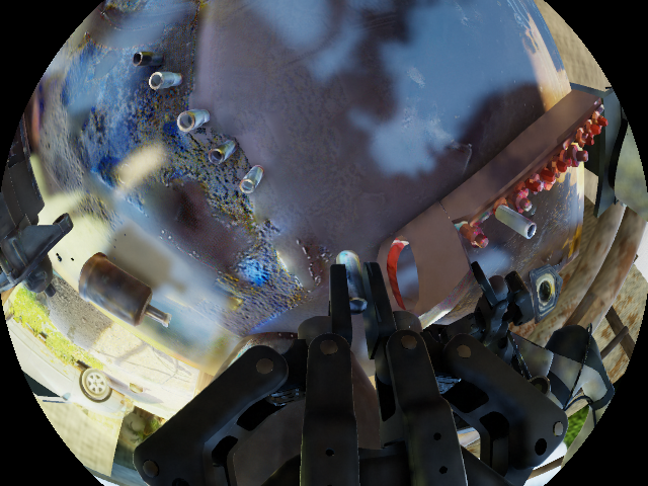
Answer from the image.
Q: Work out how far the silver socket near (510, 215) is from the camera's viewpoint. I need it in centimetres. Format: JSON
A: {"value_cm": 12}
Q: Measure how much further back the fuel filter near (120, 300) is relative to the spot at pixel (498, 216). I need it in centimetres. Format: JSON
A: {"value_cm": 10}
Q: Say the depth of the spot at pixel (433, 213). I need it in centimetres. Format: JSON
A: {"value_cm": 19}
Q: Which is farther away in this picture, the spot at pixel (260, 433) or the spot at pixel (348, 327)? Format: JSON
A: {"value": "spot at pixel (260, 433)"}
